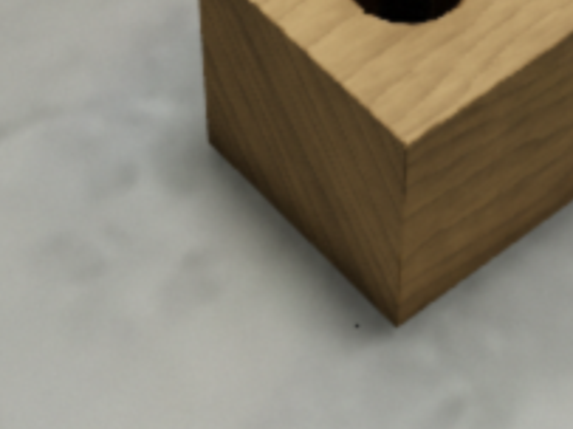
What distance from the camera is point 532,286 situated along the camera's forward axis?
1.174ft

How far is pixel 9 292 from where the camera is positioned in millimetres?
359

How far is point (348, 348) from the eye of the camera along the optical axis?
1.153ft

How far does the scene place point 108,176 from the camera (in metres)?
0.372

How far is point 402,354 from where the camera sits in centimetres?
35.1

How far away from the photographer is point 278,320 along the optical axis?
355 mm

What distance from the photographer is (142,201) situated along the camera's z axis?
0.369m

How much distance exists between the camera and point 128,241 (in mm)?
364
